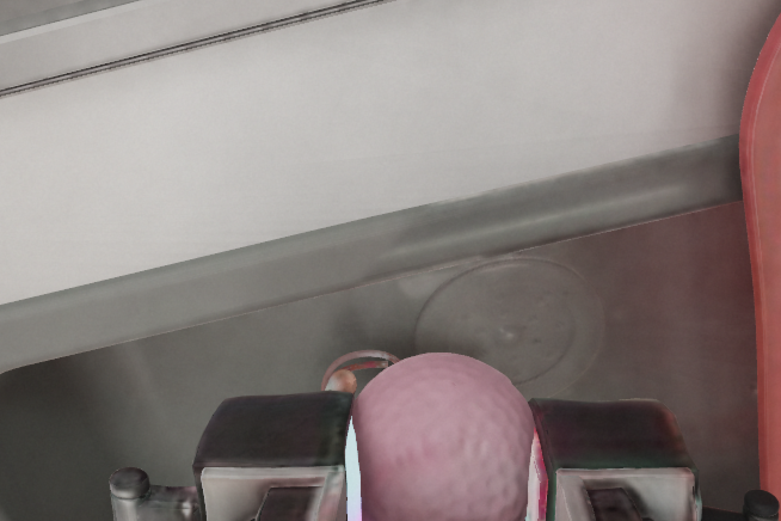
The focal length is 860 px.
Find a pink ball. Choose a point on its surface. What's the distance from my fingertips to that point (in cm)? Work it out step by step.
Where the fingertips would meet: pixel (438, 421), depth ~ 18.6 cm
Pink ball: pixel (436, 439), depth ~ 15.7 cm
Ahead = object depth - fingertip depth = 15.7 - 18.6 = -2.9 cm
Right of the fingertips ~ -0.2 cm
Down from the fingertips ~ -0.5 cm
Total distance = sqrt(ahead**2 + right**2 + down**2) = sqrt((-2.9)**2 + (-0.2)**2 + (-0.5)**2) = 2.9 cm
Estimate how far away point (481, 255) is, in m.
0.187
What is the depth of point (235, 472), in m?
0.148
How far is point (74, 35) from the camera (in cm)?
15.2
